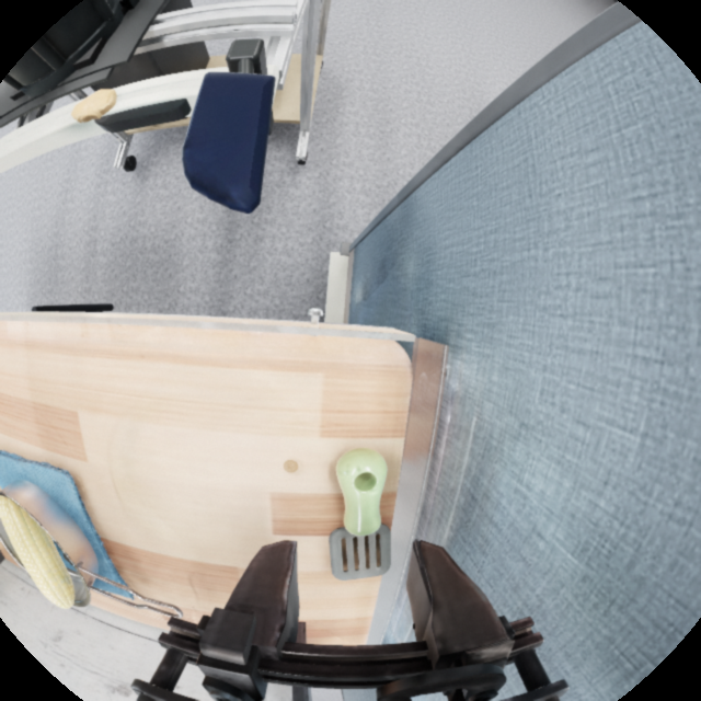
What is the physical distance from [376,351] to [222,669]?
12.6 cm

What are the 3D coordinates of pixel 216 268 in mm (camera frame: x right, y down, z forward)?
(-294, -179, 606)

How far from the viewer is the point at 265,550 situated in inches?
3.11

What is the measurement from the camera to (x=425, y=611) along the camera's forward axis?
6.0 centimetres

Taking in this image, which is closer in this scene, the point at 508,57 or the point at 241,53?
the point at 241,53

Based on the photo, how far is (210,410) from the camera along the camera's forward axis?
0.125 metres

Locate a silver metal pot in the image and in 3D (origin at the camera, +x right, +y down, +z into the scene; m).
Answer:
[62, 525], at (-0.172, 0.105, 0.101)

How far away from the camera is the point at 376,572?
140 millimetres

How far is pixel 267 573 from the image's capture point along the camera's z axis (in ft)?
0.226

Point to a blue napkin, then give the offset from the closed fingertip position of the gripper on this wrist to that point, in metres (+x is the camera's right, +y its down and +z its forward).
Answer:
(50, 484), offset (-0.185, 0.008, 0.019)

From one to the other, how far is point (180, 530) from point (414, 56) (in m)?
1.101

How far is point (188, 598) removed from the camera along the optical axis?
138 mm

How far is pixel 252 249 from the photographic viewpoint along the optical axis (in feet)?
2.008

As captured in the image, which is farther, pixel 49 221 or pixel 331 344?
pixel 49 221

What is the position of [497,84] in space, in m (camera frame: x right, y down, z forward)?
(0.472, -0.850, 0.625)

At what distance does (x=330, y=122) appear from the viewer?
0.589 meters

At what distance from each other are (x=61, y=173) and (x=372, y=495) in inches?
42.21

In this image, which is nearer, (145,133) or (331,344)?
(331,344)

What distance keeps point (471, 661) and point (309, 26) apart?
533mm
